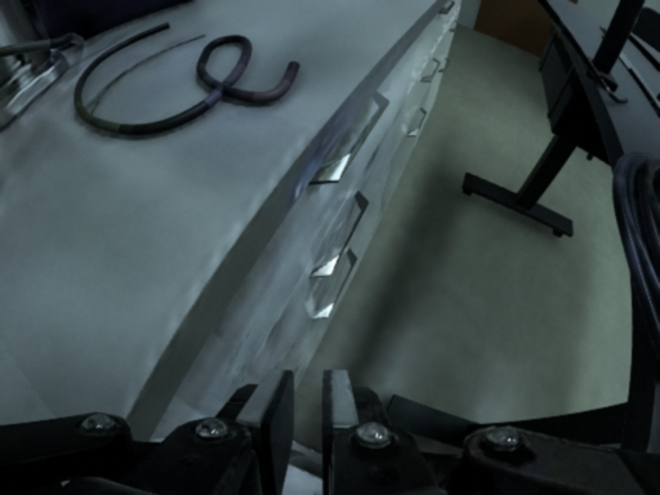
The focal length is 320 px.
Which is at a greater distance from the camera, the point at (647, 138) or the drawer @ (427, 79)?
The drawer @ (427, 79).

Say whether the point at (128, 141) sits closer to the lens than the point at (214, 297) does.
No.

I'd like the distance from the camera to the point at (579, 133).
About 49.2 cm.

